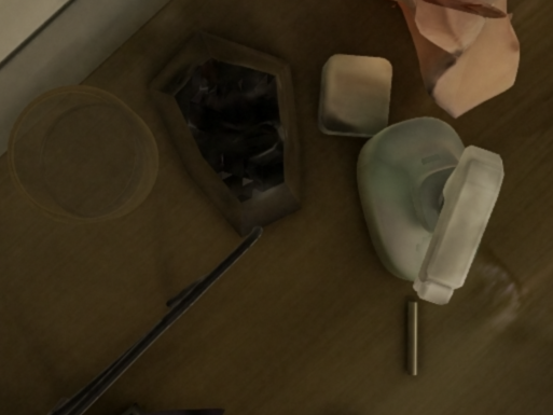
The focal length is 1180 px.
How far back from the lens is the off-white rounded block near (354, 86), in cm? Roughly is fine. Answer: 87
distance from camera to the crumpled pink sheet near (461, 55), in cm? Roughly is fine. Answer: 81
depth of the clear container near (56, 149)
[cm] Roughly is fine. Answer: 91
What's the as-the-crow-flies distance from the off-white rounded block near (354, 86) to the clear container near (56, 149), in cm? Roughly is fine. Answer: 23
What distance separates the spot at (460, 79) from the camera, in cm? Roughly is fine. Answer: 83
